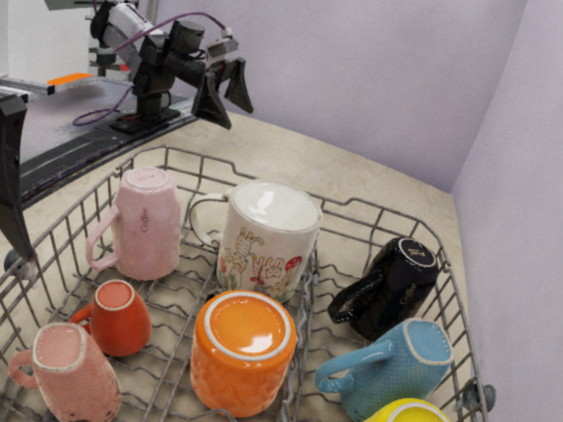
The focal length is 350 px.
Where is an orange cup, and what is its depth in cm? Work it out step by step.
Pixel: (256, 328)
Edges: (193, 338), (287, 368)
Size in the image = √((287 - 193)² + (368 - 338)²) = 99 px
Physical size ≈ 7.9 cm
Distance = focal length · physical size / size in the image = 350 · 7.9 / 99 = 27.9 cm
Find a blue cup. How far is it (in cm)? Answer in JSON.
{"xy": [418, 354], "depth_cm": 25.7}
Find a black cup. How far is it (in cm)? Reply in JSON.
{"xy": [375, 309], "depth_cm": 37.0}
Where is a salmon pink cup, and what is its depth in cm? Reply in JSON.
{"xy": [61, 347], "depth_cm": 21.0}
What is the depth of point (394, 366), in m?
0.267
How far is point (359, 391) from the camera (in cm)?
29.7
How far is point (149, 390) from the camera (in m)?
0.303
